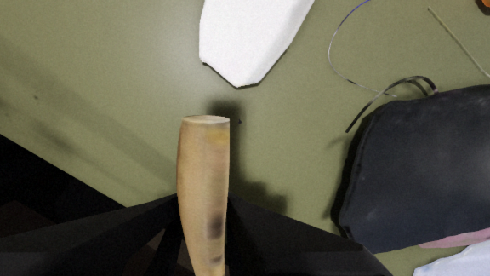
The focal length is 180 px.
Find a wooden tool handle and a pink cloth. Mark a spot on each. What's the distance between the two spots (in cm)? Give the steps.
Wooden tool handle: at (204, 157), depth ~ 7.0 cm
Pink cloth: at (469, 238), depth ~ 18.5 cm
Gap across the image ~ 27.1 cm
Depth gap = 18.5 - 7.0 = 11.5 cm
Total distance = sqrt(gap across the image**2 + depth gap**2) = sqrt(27.1**2 + 11.5**2) = 29.4 cm
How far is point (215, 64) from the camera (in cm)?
13.3
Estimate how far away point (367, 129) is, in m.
0.142
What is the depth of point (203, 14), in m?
0.125
